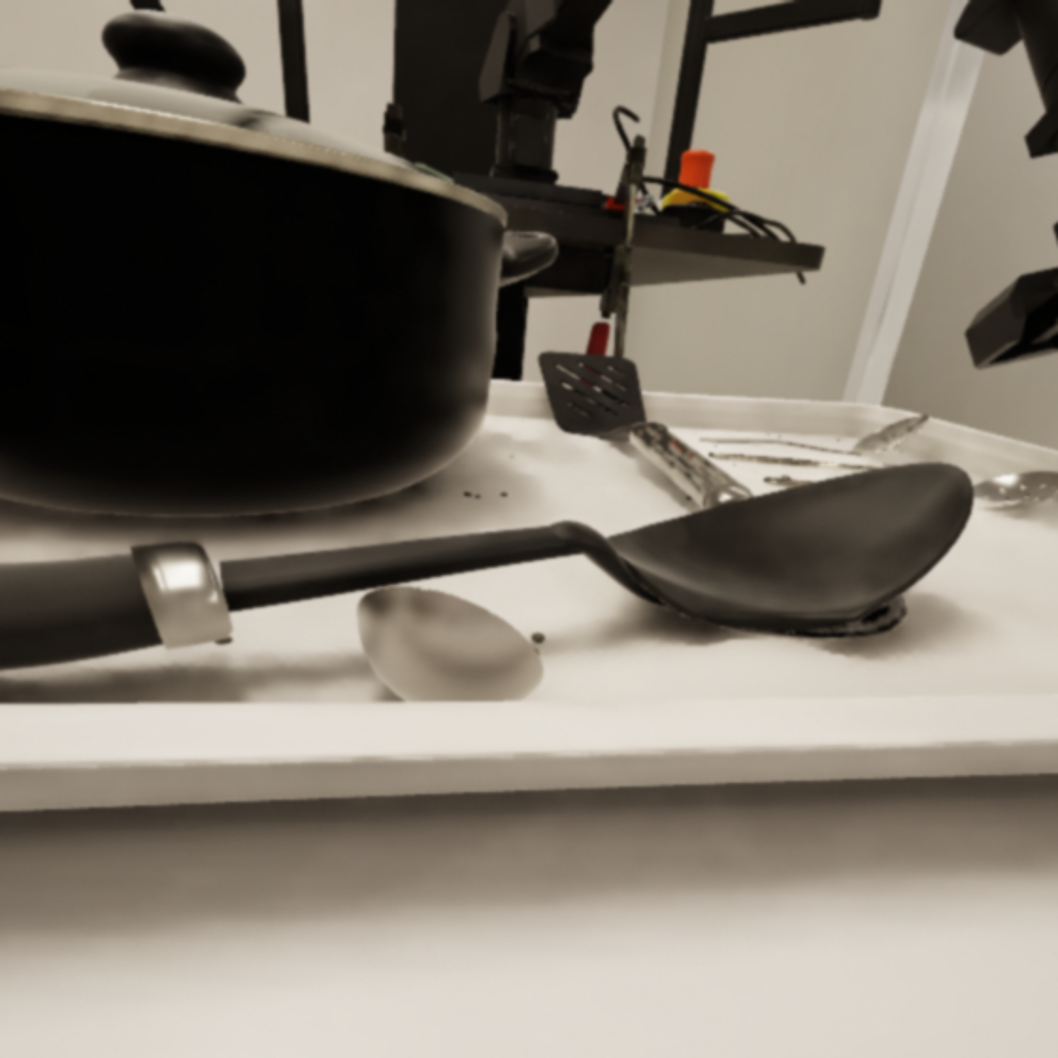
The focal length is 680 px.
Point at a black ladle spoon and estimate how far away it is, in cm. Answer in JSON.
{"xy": [745, 579], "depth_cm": 20.3}
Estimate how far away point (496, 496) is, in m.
0.29
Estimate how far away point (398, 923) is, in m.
0.09
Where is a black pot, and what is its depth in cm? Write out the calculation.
Pixel: (165, 302)
Edge pixels: (201, 516), (252, 152)
Apparent size = √((252 − 201)² + (516 − 152)²) = 368 px
Physical size ≈ 10.3 cm
Distance = focal length × physical size / apparent size = 680 × 10.3 / 368 = 19.0 cm
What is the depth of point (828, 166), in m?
1.66
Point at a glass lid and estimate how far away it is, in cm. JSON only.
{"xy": [198, 74], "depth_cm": 23.9}
